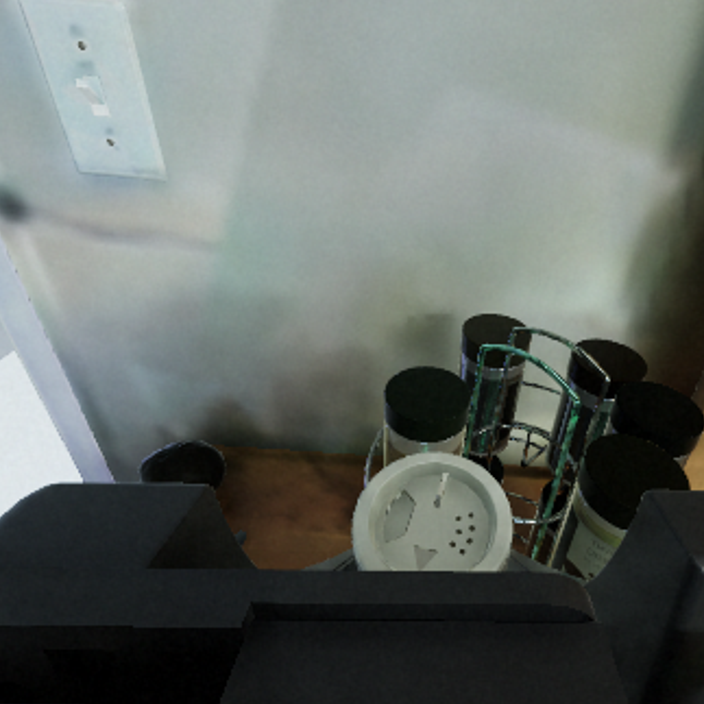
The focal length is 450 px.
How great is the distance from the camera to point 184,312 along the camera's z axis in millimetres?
445

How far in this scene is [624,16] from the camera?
0.234 meters

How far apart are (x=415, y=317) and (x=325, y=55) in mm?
205

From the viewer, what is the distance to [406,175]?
1.066 feet

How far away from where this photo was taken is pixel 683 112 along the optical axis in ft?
0.824

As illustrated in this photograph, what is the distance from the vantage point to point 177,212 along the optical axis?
0.387m

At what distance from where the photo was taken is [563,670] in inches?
1.28

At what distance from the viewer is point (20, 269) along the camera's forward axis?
1.489 ft

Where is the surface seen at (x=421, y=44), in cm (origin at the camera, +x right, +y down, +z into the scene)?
(5.3, -20.0, 27.4)

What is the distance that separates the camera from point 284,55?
0.987 ft

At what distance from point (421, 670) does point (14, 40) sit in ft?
1.431

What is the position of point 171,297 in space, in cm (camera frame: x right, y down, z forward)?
(-13.9, -5.3, 43.8)

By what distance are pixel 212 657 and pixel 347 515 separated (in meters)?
0.426
